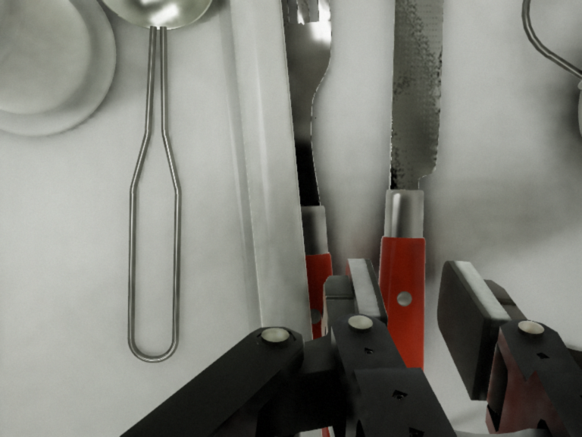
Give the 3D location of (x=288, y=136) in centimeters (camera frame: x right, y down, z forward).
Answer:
(-0.1, -2.3, 15.9)

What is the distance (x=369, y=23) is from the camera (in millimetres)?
187

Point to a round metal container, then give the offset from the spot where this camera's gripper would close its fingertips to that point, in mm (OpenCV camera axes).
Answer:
[565,65], offset (39, -62, -18)

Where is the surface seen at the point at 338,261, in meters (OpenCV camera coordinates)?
(0.016, 0.014, 0.191)

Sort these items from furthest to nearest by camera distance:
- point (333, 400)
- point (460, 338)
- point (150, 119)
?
point (150, 119) → point (460, 338) → point (333, 400)

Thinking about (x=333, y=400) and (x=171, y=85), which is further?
(x=171, y=85)

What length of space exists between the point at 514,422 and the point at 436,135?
10.0 cm

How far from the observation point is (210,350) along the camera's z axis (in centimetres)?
18.6

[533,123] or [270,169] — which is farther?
[533,123]

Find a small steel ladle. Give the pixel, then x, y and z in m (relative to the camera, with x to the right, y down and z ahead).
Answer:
(165, 20), at (-0.039, -0.061, 0.179)

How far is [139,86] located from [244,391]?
11.4 cm

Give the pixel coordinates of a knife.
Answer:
[410, 245]

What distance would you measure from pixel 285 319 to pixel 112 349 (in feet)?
0.20

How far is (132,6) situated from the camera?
0.579 feet

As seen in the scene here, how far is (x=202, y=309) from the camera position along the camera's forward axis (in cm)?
18.5

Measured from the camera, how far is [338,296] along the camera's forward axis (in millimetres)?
149

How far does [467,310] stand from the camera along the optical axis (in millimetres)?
143

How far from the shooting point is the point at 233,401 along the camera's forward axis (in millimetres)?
100

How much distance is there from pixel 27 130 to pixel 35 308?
56mm

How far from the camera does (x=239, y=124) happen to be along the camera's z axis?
7.14 inches
